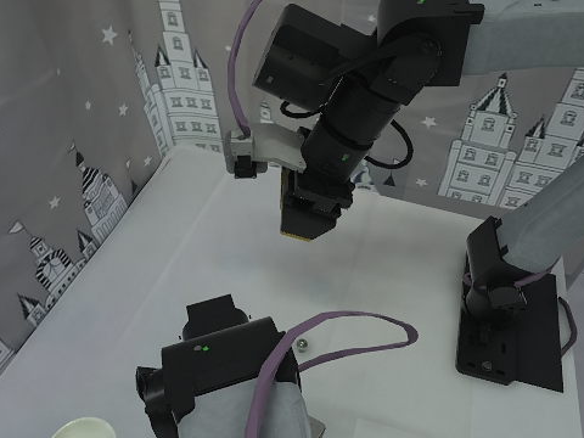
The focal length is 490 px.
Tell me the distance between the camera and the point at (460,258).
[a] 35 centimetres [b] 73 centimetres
b

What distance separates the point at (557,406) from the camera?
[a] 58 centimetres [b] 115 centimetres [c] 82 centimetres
a

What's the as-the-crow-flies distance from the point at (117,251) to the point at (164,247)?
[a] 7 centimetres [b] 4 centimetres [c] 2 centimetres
a

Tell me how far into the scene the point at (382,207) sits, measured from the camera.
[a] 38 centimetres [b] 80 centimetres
b

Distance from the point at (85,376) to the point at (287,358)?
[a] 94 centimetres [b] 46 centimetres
b

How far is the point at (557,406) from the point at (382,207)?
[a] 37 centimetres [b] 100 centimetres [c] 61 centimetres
a

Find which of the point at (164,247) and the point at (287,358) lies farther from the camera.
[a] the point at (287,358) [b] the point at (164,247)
b

